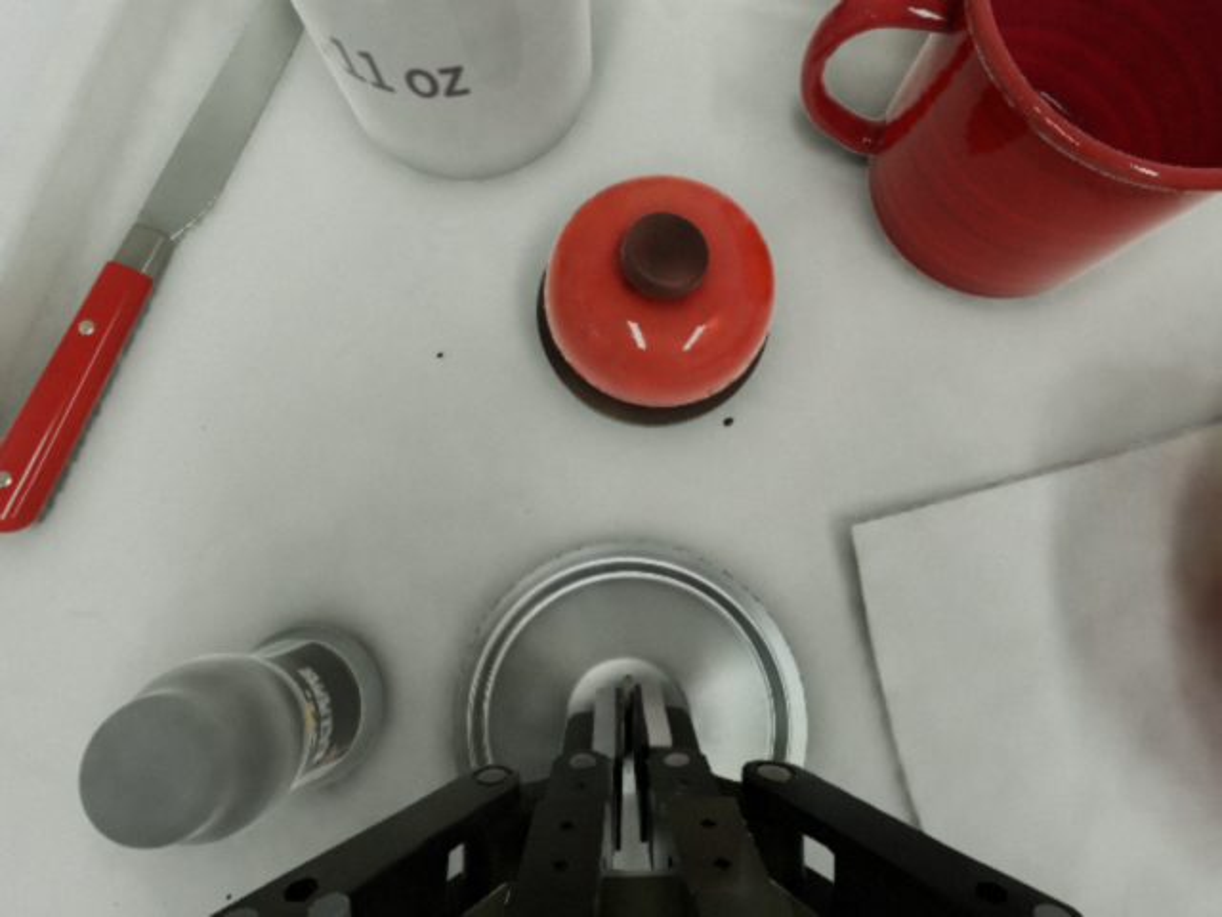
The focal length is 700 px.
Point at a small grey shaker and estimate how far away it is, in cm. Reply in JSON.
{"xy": [155, 770], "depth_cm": 13.1}
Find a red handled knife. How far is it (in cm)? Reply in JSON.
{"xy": [46, 404], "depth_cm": 20.5}
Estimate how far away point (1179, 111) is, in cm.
19.6
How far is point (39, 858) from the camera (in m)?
0.195
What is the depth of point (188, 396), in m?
0.216
